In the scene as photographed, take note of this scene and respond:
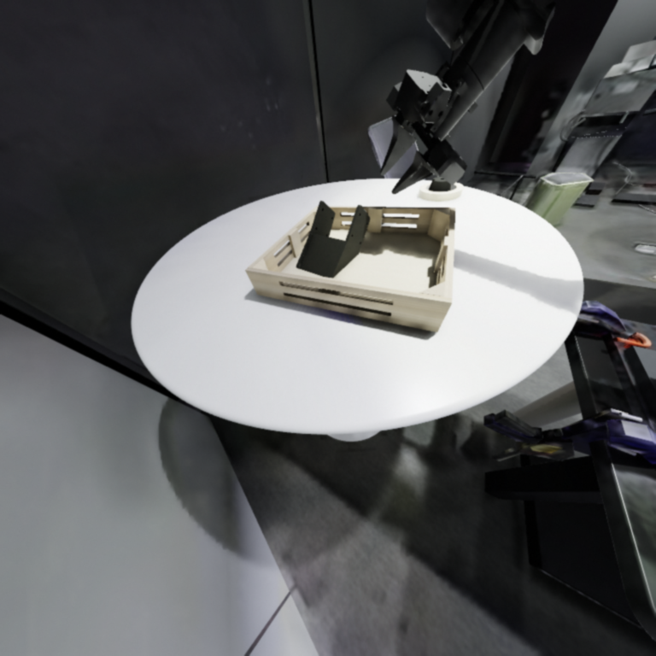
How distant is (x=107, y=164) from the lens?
646mm

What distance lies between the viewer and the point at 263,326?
0.971 feet

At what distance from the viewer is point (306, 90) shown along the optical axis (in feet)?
3.00

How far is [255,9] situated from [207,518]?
183.9 cm

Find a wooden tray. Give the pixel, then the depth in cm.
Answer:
(394, 272), 34.2 cm

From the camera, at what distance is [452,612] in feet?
2.35

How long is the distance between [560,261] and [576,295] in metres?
0.09

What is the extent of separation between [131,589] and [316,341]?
2.117 feet

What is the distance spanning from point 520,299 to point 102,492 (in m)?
0.94

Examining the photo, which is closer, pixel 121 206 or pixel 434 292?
pixel 434 292

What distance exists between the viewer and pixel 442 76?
266 mm

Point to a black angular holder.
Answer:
[324, 254]

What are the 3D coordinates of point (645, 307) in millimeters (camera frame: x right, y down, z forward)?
(665, -44, 401)

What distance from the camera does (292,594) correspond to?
78.5 cm

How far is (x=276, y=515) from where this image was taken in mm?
946

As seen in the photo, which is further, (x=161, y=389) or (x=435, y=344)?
(x=161, y=389)

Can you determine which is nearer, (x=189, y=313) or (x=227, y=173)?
(x=189, y=313)

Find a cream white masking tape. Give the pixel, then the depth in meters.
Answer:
[433,196], 0.522 meters

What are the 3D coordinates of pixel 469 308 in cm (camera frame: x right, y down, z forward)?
(20.0, -2.7, 27.1)

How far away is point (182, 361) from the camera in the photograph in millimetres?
270
